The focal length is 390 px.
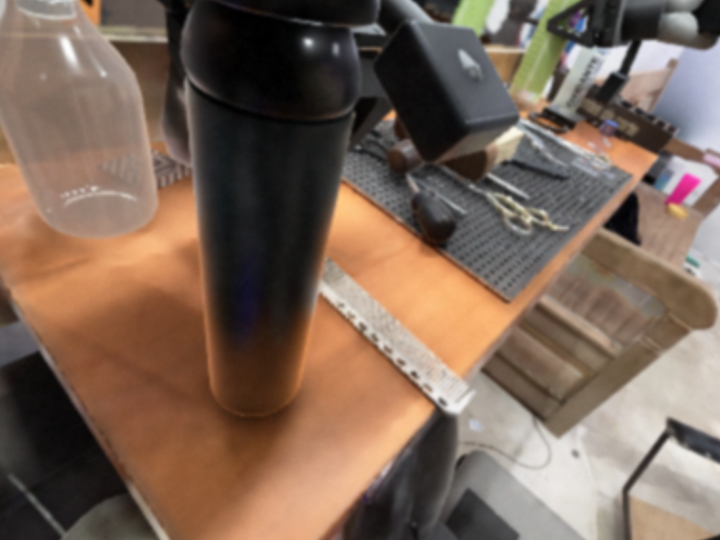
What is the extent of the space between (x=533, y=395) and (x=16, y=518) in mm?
1370

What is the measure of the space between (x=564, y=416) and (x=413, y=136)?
1.407 meters

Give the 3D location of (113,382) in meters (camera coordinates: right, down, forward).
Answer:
(-0.107, 0.050, 0.176)

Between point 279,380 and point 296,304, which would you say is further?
point 279,380

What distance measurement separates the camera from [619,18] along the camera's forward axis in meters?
0.499

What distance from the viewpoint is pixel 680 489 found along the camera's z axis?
125.1 centimetres

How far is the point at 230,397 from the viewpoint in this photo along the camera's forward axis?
6.47 inches

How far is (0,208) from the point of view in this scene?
0.238 meters

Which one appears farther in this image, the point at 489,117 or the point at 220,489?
the point at 220,489

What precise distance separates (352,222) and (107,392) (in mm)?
189

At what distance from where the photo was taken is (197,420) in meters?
0.171

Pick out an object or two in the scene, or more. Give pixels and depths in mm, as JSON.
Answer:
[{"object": "white comb", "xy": [405, 348], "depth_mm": 218}, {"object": "green bottle", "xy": [531, 88], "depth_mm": 622}, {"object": "gold handled scissors", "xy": [486, 195], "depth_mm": 366}, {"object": "black bottle", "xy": [258, 359], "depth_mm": 144}]

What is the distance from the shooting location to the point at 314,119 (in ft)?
0.291

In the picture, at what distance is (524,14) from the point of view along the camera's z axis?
2.099 ft

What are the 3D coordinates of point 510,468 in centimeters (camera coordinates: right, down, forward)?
(48.8, 63.8, 119.2)

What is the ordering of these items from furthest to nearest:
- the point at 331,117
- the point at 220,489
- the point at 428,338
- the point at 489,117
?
the point at 428,338, the point at 220,489, the point at 489,117, the point at 331,117

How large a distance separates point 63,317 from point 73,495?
0.597ft

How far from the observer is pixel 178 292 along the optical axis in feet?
0.719
